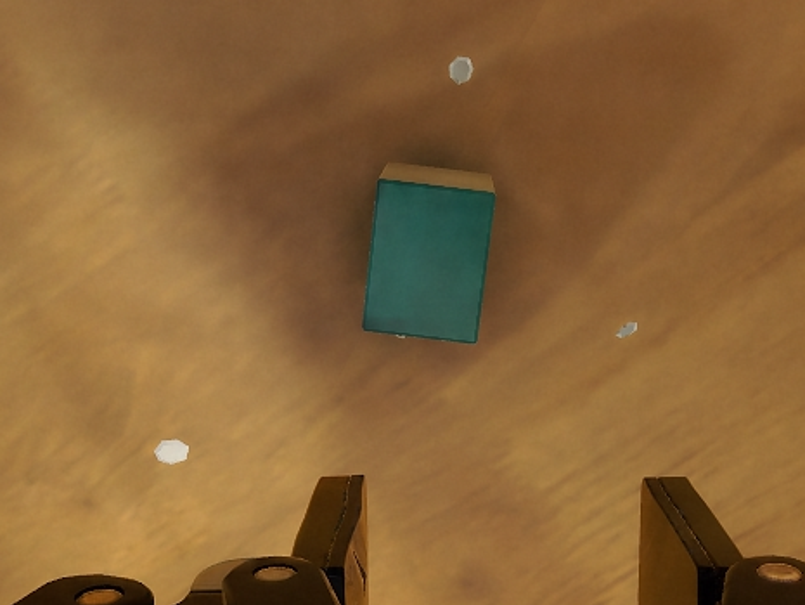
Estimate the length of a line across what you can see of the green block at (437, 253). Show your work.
True size ≈ 2.3 cm
Edge pixels: (370, 245), (488, 259)
Size in pixels = sqrt((488 - 370)^2 + (259 - 245)^2) = 119 px
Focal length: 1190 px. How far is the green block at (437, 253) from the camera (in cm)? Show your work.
Distance = focal length * true size / size in pixels = 1190 * 2.3 / 119 = 23.0 cm
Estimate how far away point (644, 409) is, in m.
0.277
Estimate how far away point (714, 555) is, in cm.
14.5
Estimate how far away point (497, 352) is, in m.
0.275
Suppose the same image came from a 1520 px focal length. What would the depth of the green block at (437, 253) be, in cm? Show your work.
Distance = focal length * true size / size in pixels = 1520 * 2.3 / 119 = 29.4 cm
